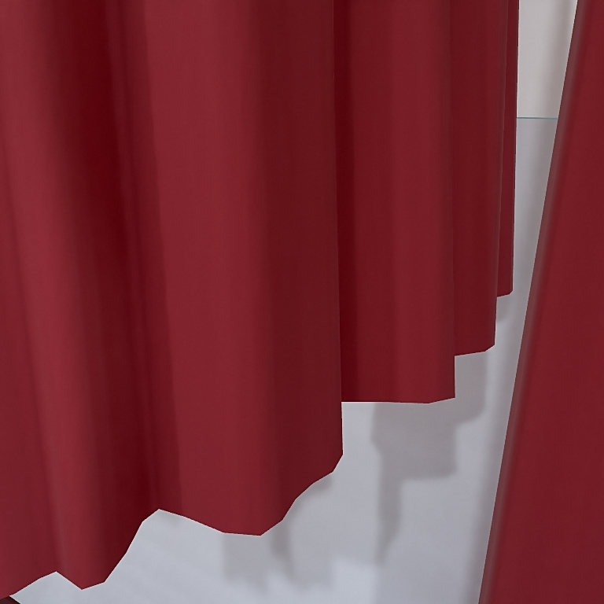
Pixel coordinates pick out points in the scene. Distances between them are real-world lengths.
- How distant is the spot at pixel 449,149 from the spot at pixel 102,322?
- 17.6 centimetres.
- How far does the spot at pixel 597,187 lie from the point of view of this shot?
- 11.6 centimetres.
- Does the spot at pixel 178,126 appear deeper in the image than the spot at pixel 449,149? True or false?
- False.
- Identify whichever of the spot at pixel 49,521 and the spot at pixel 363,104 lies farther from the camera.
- The spot at pixel 363,104.
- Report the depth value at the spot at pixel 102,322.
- 20.8 centimetres.
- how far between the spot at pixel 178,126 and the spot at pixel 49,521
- 13.6 centimetres.
